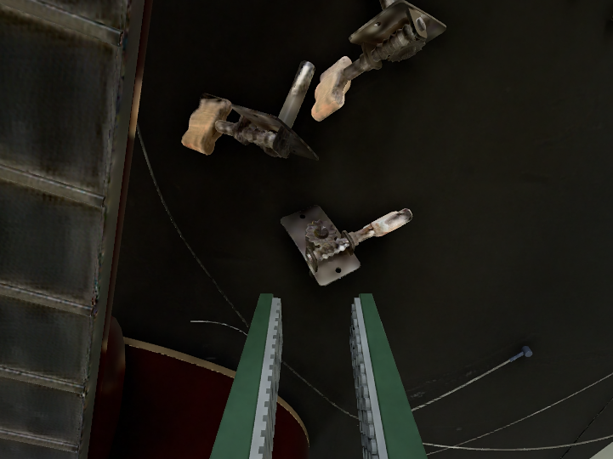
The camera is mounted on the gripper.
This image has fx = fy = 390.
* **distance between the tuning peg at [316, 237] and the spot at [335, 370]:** 4 inches
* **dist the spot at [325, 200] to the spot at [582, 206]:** 5 inches
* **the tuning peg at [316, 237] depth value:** 6 inches
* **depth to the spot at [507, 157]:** 6 inches
